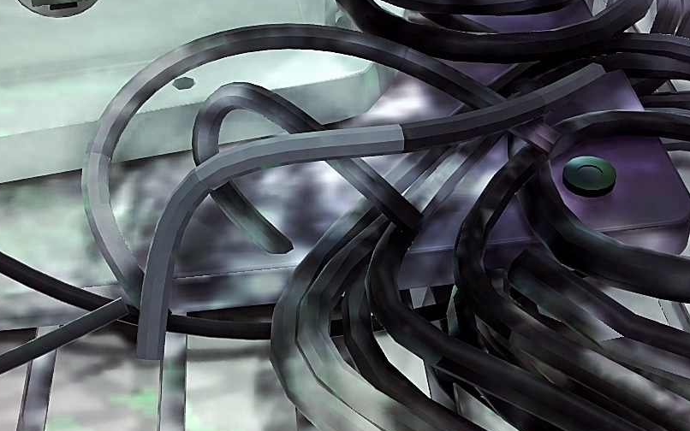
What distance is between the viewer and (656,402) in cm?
20.1

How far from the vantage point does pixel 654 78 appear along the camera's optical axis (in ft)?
1.042

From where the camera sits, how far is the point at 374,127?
21.8 cm

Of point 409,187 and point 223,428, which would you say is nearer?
point 223,428

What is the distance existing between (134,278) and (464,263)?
7.1cm

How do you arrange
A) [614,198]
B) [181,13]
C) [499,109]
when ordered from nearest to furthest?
[499,109] < [614,198] < [181,13]

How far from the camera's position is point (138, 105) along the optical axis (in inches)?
9.81

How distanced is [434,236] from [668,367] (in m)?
0.064

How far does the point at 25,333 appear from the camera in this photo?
261mm

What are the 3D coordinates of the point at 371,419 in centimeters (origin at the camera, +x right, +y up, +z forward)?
(0.5, -3.7, 20.1)

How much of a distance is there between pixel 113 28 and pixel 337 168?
0.085 metres

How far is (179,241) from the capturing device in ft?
0.745

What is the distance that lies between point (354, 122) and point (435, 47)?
3.0 centimetres

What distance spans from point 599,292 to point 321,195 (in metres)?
0.074

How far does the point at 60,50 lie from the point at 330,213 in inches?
3.26

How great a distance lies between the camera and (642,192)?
0.260m

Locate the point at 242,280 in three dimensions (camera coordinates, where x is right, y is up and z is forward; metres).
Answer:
(-0.023, -0.015, 0.249)

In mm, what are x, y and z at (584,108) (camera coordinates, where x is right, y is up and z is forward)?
(63, 28, 288)

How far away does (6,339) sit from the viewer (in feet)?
0.849

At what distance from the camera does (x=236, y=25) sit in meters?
0.288

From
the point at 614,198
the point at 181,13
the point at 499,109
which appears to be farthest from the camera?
the point at 181,13

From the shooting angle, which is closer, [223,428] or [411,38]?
[223,428]
